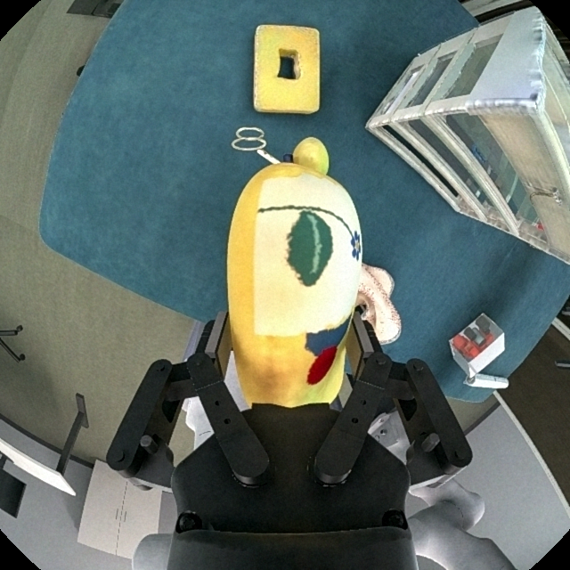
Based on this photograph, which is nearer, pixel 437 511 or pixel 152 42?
pixel 152 42

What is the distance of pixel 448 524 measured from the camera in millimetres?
282

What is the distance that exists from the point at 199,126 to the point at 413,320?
1.538 feet

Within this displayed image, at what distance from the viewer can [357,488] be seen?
0.06 metres

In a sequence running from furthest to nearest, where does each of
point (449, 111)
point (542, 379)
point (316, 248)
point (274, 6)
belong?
point (542, 379) > point (274, 6) > point (449, 111) > point (316, 248)

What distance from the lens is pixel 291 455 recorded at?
75 mm

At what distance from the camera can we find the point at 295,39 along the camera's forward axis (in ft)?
0.63

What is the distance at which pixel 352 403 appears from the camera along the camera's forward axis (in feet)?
0.29

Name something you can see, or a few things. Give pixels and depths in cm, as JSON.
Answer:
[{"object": "clear box", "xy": [468, 345], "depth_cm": 45.1}, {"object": "yellow sponge", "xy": [305, 93], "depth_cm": 22.7}]

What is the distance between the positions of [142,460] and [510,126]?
26.5cm

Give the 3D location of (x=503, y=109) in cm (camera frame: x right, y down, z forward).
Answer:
(12.8, -10.3, 8.7)

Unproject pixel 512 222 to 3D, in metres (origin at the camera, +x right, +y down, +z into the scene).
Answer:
(0.270, -0.074, 0.217)

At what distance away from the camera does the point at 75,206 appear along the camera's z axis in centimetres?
27.3

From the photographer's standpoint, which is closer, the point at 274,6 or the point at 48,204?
the point at 274,6

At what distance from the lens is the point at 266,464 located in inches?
2.55

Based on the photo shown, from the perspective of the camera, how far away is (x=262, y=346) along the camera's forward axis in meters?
0.12

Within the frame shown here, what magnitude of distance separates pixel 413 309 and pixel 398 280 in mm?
80

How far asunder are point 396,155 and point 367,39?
0.558ft
